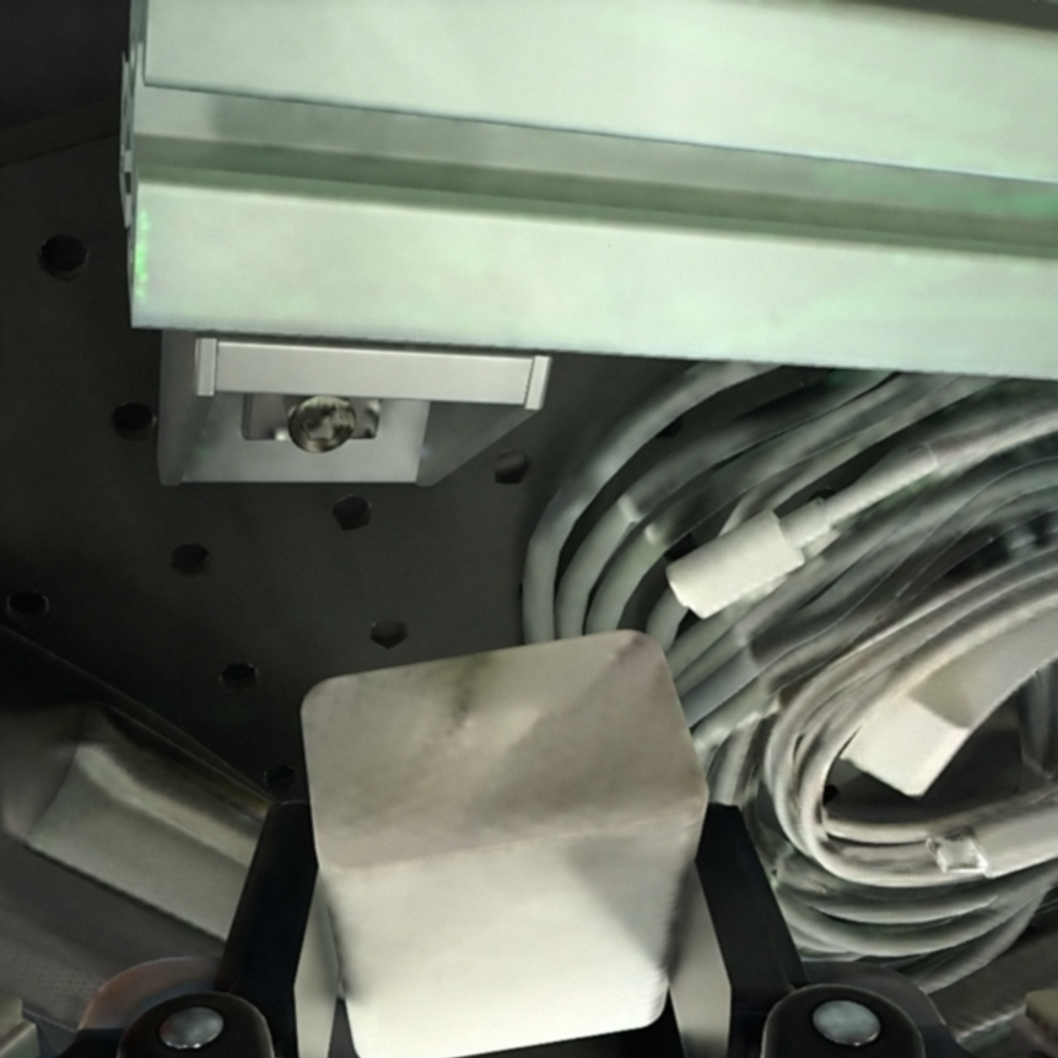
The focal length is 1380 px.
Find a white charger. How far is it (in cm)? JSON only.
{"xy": [538, 802], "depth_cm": 13.1}
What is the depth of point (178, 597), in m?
0.211
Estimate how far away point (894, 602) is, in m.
0.236
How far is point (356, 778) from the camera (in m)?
0.133
